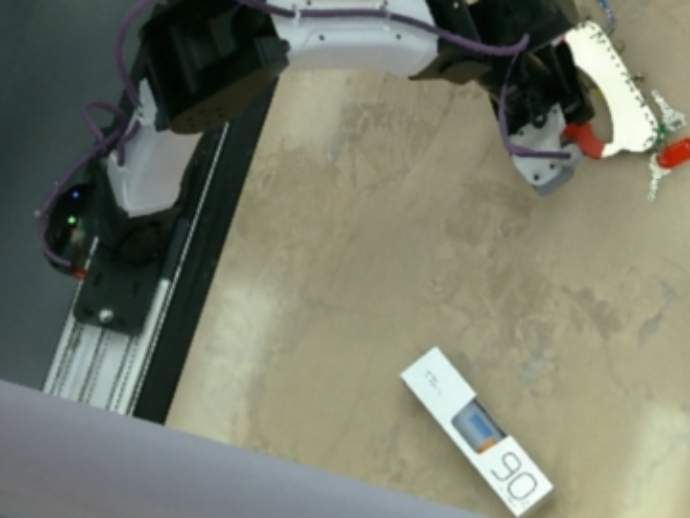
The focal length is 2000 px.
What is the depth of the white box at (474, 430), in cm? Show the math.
True size ~ 18.7 cm
Endpoints: (416, 360), (538, 508)
Size in the image = sqrt((538 - 416)**2 + (508 - 360)**2) = 192 px
Distance = focal length * true size / size in the image = 2000 * 18.7 / 192 = 194.8 cm
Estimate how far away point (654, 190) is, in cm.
204.1
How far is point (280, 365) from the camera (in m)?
2.011
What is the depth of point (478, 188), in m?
2.055
